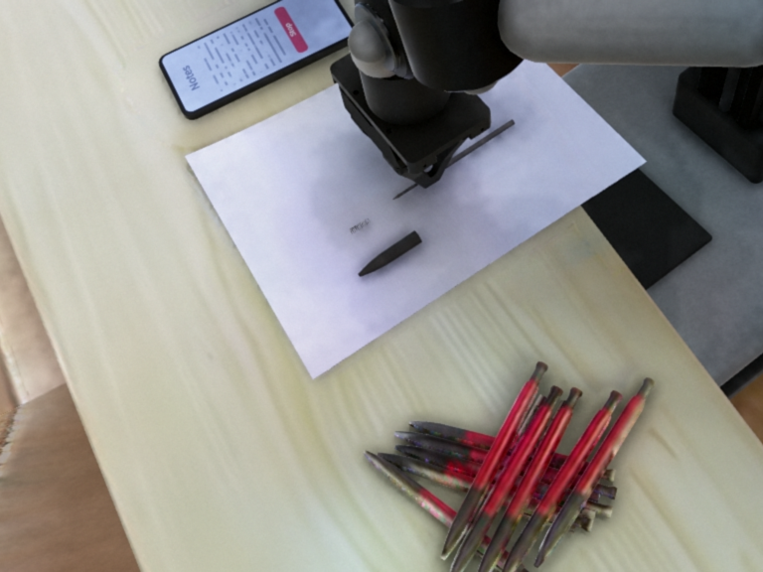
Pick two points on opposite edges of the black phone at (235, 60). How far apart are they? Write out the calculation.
Actual size ≈ 15.9 cm
Opposite edges: (171, 91), (343, 8)
Size in pixels = √((343 − 171)² + (91 − 8)²) = 191 px
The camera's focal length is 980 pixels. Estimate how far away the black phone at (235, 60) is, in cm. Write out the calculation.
Depth = focal length × actual size / size in pixels = 980 × 15.9 / 191 = 81.6 cm
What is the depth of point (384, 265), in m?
0.711
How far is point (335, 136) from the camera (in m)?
0.774
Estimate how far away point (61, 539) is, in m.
1.045
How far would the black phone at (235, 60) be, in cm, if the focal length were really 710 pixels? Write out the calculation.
Depth = focal length × actual size / size in pixels = 710 × 15.9 / 191 = 59.1 cm
